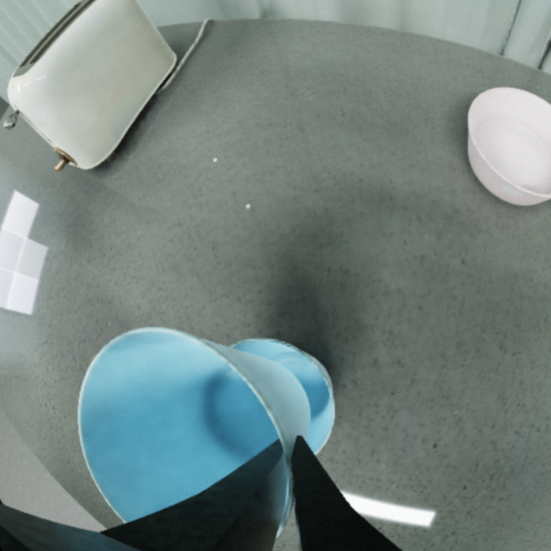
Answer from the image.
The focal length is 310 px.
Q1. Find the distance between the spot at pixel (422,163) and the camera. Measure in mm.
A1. ~254 mm

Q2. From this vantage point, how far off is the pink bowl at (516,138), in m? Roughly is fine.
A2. ~0.22 m

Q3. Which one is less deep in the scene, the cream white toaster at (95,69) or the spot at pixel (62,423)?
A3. the cream white toaster at (95,69)

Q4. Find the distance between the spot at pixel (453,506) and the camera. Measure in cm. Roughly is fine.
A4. ~18 cm

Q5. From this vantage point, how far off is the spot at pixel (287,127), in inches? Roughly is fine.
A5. ~12 in

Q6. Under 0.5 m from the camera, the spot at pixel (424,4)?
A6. yes

